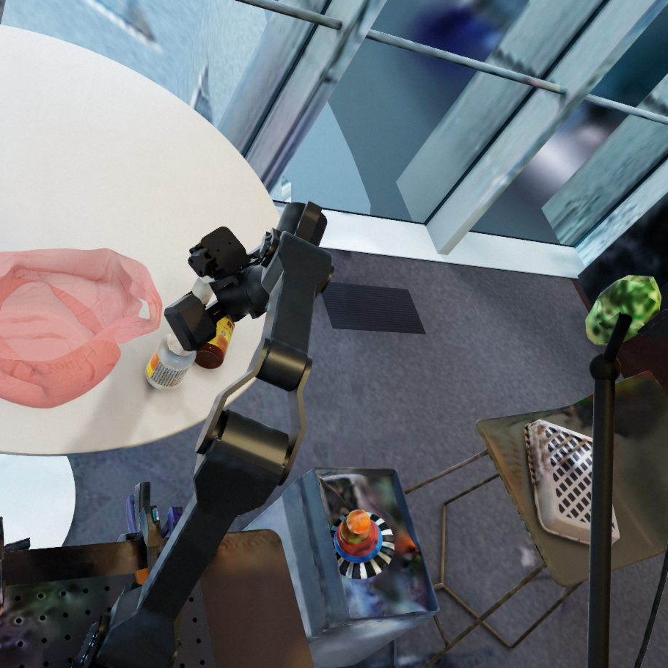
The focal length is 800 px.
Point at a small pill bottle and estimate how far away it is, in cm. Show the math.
Location: (167, 378)
Edges: (153, 355), (185, 374)
Apparent span = √((185 - 153)² + (374 - 355)²) = 37 px
Actual span ≈ 5.3 cm
Depth = focal length × actual span / apparent span = 800 × 5.3 / 37 = 114.6 cm
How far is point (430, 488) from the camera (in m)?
2.74
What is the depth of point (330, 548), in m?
1.85
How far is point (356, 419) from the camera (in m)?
2.77
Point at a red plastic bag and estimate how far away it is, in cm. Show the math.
Location: (45, 322)
Edges: (56, 248), (56, 406)
Apparent span = 406 - 248 = 158 px
Actual span ≈ 20.8 cm
Depth = focal length × actual span / apparent span = 800 × 20.8 / 158 = 105.3 cm
